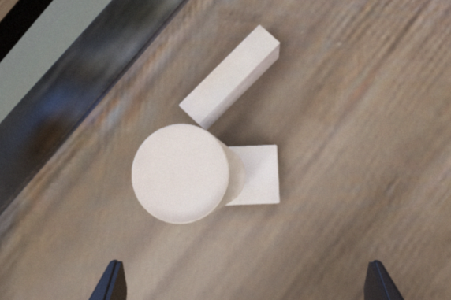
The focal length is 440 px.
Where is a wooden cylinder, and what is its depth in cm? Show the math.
Pixel: (175, 177)
Edges: (147, 211), (219, 140)
Size in pixels = √((219 − 147)² + (211 − 140)²) = 101 px
True size ≈ 3.0 cm
Depth = focal length × true size / size in pixels = 440 × 3.0 / 101 = 13.1 cm
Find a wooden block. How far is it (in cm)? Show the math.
Pixel: (229, 73)
Edges: (192, 118), (273, 36)
Size in pixels = √((273 − 192)² + (118 − 36)²) = 115 px
True size ≈ 6.0 cm
Depth = focal length × true size / size in pixels = 440 × 6.0 / 115 = 23.0 cm
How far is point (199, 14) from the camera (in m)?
0.266
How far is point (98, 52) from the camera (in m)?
0.262
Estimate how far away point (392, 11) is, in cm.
25.8
